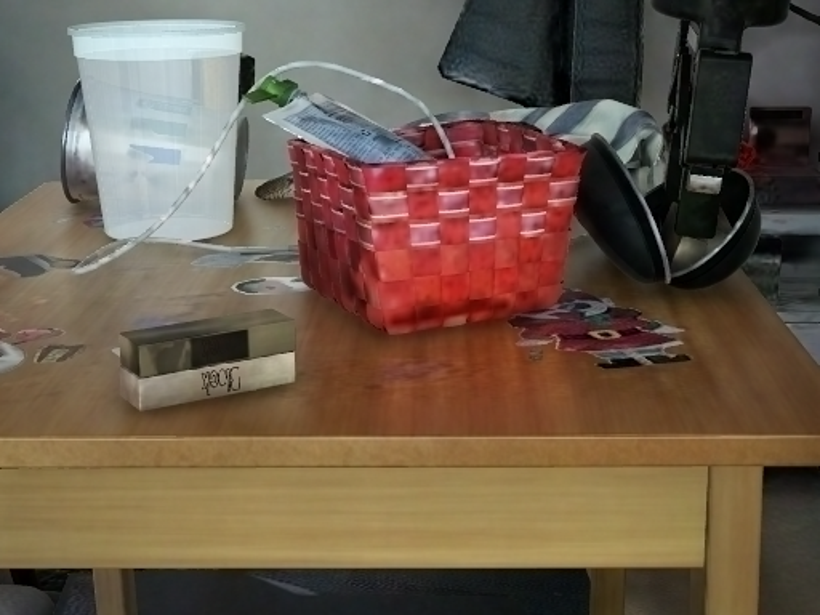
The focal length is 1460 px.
<question>Sanity check: how long is the block near 226,343 really? Report lengths in metres. Leave out the unit.</question>
<answer>0.078</answer>
<question>Taking depth into account, what's the distance between the red basket near 460,237 and the block near 226,343? Report lengths in metres. Leave out the unit.</question>
<answer>0.154</answer>
